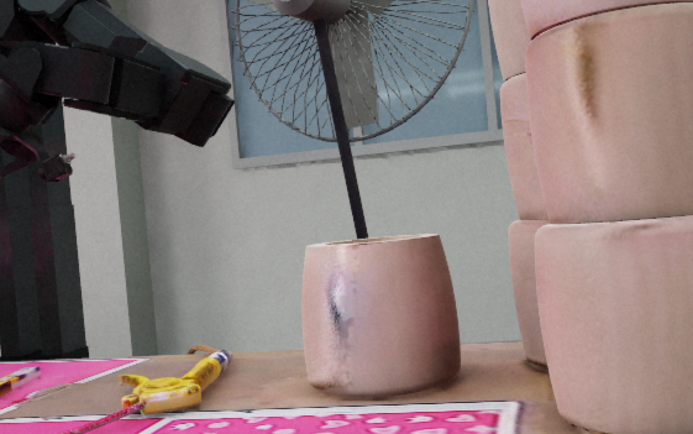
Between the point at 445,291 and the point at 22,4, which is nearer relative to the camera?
the point at 445,291

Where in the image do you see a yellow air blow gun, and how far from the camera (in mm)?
(206, 372), 706 mm

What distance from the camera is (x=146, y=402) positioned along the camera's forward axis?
2.042 feet

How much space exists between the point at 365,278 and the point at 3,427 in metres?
0.334

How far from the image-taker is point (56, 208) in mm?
1456

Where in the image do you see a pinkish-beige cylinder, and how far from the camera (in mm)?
(395, 289), 615 mm

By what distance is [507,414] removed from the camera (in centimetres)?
53.8

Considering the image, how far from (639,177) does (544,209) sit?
0.199 m

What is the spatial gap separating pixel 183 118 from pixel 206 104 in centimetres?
5.5

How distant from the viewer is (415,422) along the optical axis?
0.541m

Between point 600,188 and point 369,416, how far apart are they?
0.244m

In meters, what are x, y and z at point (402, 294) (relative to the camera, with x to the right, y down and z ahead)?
(0.046, 0.064, 0.616)

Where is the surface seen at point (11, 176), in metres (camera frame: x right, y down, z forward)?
(-0.659, -0.080, 1.485)

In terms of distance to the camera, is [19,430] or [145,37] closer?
[19,430]

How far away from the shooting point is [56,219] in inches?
57.21

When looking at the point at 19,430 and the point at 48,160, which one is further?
the point at 48,160

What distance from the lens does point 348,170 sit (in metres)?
1.572

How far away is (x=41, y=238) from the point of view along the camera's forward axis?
4.735 feet

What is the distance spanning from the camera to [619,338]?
0.445 m
